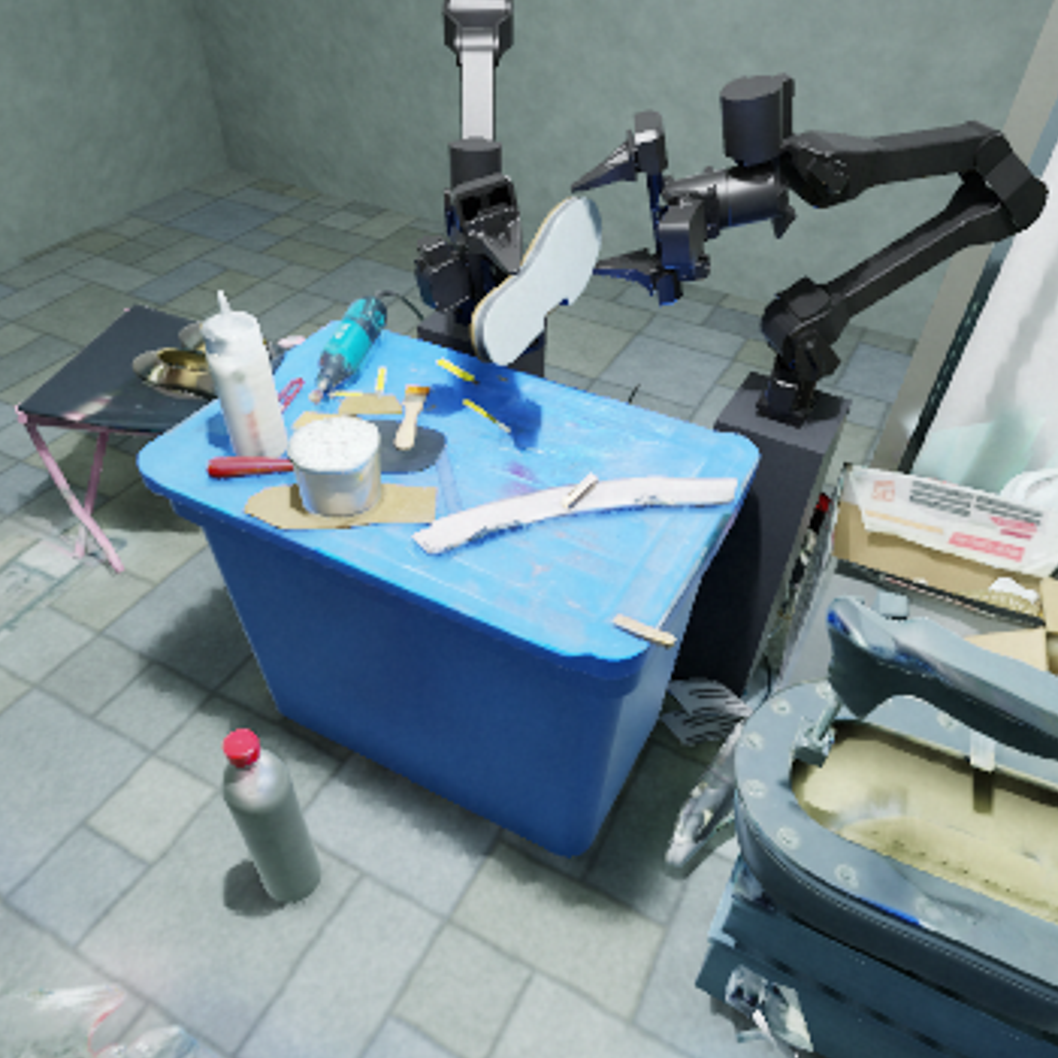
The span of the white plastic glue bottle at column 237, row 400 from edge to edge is 6 cm.
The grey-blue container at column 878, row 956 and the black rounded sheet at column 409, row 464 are 71 cm apart.
